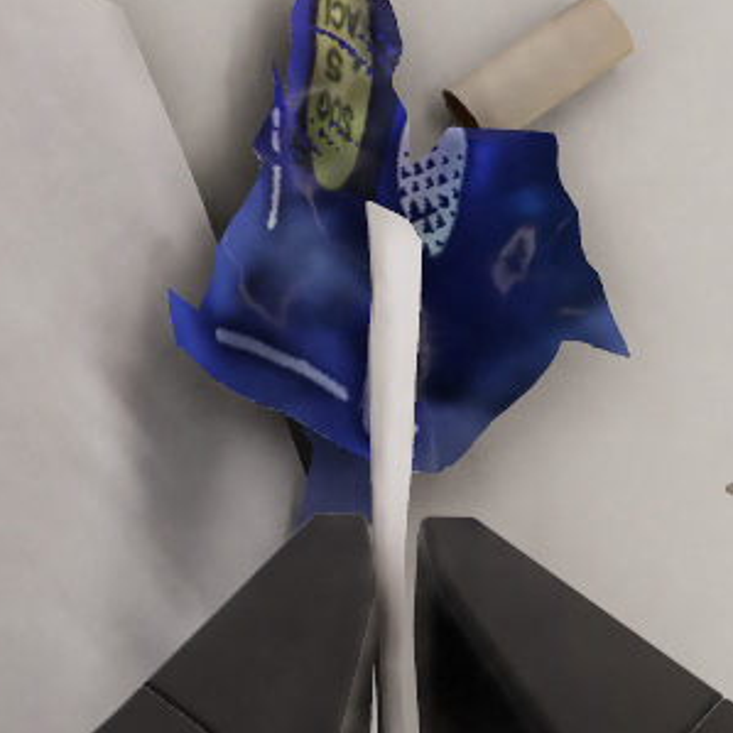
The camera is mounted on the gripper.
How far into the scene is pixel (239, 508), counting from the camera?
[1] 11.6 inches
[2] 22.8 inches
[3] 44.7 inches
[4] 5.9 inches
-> 4
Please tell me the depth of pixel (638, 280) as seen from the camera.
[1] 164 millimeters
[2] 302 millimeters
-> 1
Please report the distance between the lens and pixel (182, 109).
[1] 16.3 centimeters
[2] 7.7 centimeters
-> 1
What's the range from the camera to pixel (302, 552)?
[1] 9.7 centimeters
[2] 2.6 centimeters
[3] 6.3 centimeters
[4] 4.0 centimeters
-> 1
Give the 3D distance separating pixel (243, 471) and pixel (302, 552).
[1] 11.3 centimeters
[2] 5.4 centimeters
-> 2
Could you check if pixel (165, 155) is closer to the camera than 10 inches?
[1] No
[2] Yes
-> 2
